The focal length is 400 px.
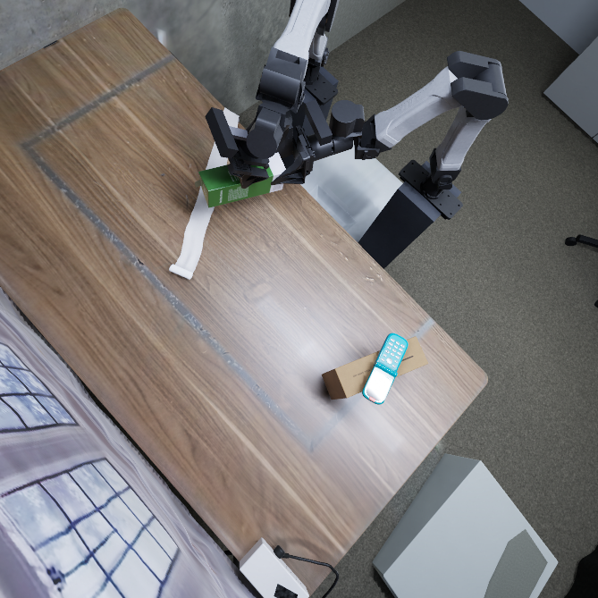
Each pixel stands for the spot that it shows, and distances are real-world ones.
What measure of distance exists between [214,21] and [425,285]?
1.463 m

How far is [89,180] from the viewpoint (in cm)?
102.2

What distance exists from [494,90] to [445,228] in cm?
144.2

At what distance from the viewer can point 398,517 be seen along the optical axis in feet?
5.678

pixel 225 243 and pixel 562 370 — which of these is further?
pixel 562 370

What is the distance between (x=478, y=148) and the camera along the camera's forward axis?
2.329 meters

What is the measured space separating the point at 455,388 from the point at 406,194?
55.2 centimetres

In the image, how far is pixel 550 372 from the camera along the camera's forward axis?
6.645 ft

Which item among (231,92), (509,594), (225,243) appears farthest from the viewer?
(231,92)

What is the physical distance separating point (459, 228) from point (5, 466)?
218.4 cm

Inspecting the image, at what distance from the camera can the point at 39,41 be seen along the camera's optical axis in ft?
3.627

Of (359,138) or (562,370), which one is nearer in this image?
(359,138)

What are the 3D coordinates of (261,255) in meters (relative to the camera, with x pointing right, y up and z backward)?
(-0.097, 0.113, -1.040)

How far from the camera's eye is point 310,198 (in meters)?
1.105

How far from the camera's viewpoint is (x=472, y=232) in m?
2.172

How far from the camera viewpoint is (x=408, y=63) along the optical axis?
241.7 cm

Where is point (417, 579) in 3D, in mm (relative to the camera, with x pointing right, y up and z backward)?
(454, -1074, -1530)

